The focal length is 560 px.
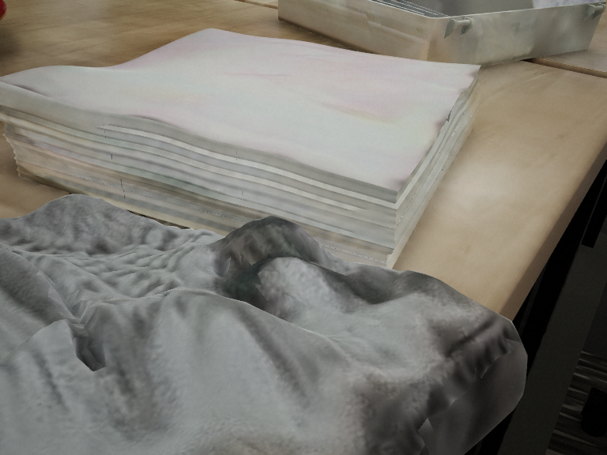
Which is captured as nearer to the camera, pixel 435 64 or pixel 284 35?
pixel 435 64

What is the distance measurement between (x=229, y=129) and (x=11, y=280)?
91 mm

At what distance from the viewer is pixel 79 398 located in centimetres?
10.2

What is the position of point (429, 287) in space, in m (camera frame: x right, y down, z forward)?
(0.032, 0.015, 0.142)

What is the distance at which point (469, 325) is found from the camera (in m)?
0.133

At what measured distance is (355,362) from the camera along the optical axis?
4.57 inches

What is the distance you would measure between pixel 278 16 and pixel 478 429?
48.4 centimetres

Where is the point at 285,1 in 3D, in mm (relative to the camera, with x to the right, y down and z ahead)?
(-17, -210, 519)

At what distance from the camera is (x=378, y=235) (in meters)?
0.180

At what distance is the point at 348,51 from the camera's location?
0.321m

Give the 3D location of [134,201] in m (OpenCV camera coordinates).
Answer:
(-0.066, -0.010, 0.219)

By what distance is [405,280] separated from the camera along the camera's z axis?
0.147m

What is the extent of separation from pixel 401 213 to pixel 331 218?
2.3cm

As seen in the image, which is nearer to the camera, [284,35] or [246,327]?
[246,327]

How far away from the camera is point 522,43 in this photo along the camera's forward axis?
45.7 cm

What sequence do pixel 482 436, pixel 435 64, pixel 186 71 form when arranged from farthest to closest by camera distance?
pixel 435 64 → pixel 186 71 → pixel 482 436

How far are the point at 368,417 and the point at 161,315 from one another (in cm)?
4.8

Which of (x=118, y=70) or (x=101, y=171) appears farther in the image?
(x=118, y=70)

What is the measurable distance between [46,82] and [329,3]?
30.7 centimetres

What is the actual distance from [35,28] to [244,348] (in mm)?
441

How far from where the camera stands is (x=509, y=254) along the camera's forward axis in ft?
0.701

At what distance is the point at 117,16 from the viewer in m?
0.510

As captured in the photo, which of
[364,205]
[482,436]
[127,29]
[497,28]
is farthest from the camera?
[127,29]
